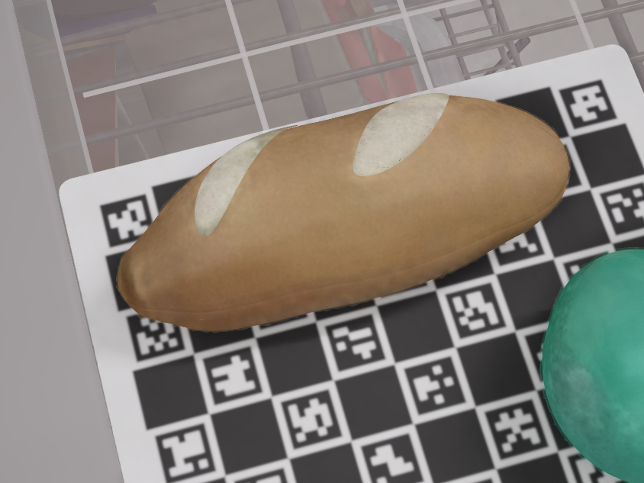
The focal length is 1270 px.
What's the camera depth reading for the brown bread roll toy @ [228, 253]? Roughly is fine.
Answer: 14 inches
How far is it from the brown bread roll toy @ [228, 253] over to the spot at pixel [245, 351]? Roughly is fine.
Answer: 2 inches
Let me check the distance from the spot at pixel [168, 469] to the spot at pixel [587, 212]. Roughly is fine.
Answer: 6 inches
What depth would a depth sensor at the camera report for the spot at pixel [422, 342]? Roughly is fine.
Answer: 16 inches
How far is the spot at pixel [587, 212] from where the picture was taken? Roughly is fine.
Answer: 16 inches
